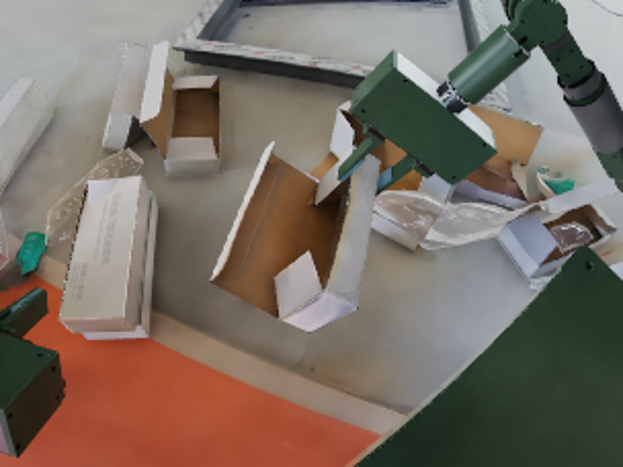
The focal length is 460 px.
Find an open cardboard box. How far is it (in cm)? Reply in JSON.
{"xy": [312, 224], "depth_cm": 58.9}
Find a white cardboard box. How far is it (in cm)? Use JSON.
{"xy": [144, 324], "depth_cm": 55.3}
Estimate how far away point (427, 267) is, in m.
0.680
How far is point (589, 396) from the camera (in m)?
0.312
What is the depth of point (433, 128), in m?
0.462
